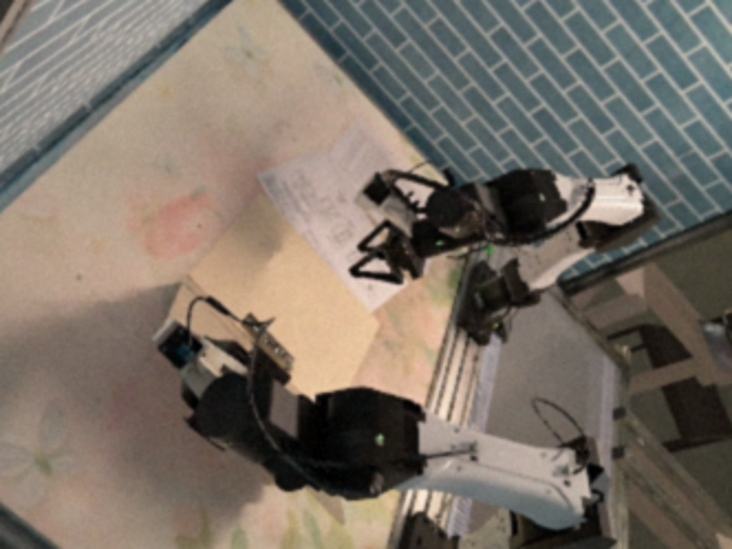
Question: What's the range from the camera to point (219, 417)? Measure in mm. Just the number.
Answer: 571

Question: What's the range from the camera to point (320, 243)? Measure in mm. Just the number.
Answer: 1226

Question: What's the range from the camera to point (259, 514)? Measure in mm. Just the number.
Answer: 923

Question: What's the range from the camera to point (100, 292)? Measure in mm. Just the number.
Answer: 879

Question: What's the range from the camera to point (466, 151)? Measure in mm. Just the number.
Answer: 1641

